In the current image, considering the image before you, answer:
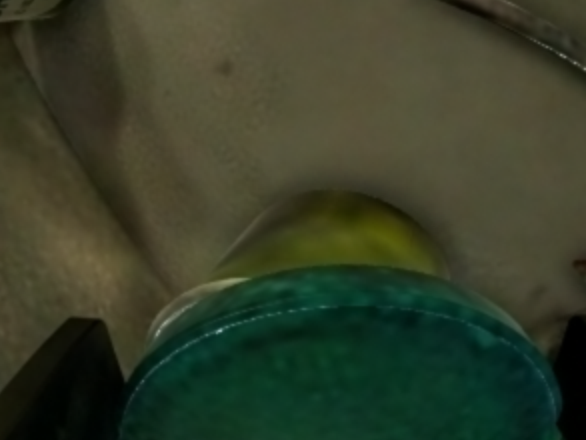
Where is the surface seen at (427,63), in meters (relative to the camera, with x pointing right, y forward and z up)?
(0.039, 0.106, 0.047)

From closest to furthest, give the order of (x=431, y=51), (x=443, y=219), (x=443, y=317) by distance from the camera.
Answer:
1. (x=443, y=317)
2. (x=431, y=51)
3. (x=443, y=219)

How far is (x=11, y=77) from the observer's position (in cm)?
14.3

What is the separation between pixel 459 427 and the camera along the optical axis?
0.185 feet

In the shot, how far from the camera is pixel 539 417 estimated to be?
5.6 cm

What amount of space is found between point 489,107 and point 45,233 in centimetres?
16.4

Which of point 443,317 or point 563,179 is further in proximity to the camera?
point 563,179

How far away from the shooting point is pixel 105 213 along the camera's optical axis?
16.3 centimetres

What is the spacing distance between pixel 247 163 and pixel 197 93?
3.1cm

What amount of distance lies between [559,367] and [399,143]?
8.1 cm

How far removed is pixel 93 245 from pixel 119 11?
0.095 meters

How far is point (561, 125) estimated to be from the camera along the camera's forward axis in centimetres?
9.8

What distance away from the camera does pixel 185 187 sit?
5.94 inches

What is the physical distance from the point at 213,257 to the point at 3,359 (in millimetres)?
93

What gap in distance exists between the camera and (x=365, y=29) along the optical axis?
0.107 m

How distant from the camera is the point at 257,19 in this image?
11.5 cm

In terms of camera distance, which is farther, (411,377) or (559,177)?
(559,177)

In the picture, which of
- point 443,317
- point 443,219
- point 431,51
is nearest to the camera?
point 443,317

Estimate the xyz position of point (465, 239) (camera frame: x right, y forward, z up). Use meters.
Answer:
(0.058, 0.124, -0.006)

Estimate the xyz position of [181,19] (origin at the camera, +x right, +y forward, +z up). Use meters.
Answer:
(-0.040, 0.122, 0.071)

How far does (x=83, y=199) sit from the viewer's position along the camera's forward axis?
6.14 inches

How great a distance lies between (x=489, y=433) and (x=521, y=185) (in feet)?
0.270

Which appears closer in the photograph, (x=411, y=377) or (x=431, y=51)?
(x=411, y=377)
